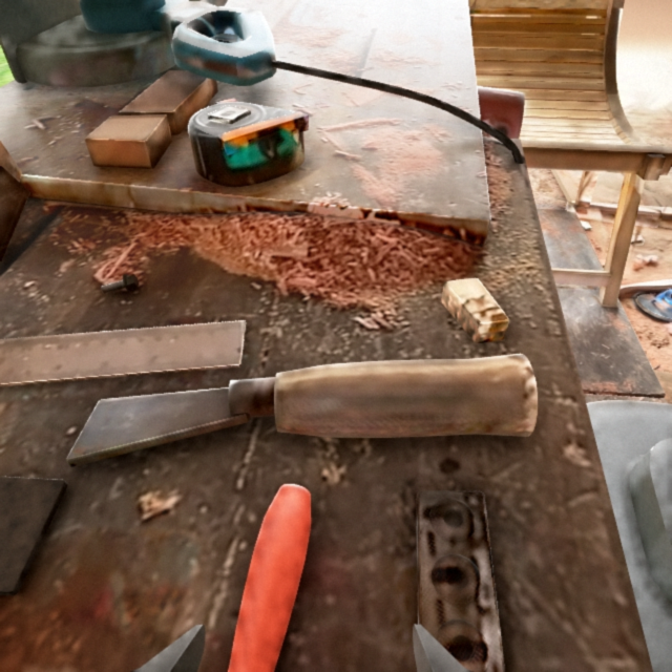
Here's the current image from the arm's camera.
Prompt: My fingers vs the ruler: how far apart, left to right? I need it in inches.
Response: left 4.8 inches

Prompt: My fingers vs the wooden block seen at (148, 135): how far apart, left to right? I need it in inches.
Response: left 5.6 inches

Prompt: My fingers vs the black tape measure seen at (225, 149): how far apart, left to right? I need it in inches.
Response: left 2.9 inches

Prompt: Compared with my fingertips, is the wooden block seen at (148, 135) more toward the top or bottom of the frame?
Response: top

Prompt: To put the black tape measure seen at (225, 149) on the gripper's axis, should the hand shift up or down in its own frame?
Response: up

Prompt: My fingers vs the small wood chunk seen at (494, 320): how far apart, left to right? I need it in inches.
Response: right 4.0 inches

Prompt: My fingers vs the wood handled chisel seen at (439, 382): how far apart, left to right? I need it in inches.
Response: right 2.2 inches

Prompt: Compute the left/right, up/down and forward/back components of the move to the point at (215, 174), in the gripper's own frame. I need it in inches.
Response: left 3.4 inches; up 7.8 inches; forward 10.6 inches

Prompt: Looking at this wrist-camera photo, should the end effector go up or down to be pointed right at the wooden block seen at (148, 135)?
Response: up

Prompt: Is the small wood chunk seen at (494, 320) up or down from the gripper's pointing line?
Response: up

